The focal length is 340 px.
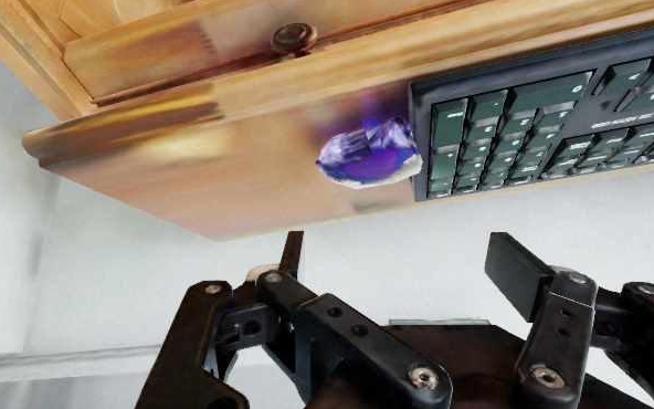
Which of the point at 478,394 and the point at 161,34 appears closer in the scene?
the point at 478,394

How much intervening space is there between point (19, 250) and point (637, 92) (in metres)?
0.53

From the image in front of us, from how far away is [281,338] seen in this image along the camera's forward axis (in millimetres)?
114

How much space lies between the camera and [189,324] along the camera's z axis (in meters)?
0.09

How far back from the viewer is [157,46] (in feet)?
0.69

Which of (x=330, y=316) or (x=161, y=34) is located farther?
(x=161, y=34)

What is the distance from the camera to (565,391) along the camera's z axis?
0.221ft

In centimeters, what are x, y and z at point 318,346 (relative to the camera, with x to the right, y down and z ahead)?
(-0.2, 3.9, 9.4)

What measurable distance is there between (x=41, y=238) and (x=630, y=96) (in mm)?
550

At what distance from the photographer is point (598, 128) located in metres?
0.21

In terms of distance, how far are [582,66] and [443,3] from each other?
0.250 feet

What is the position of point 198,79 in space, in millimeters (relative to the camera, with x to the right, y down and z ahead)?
(-86, -84, 225)

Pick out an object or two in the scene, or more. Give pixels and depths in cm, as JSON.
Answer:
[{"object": "black keyboard", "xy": [600, 96], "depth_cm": 18.1}]

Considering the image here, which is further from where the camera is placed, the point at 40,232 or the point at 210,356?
the point at 40,232

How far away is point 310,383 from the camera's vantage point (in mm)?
96

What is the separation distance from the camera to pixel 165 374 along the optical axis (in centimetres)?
7.6

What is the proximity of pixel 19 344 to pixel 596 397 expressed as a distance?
1.626ft

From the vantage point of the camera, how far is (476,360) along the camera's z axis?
0.273 ft
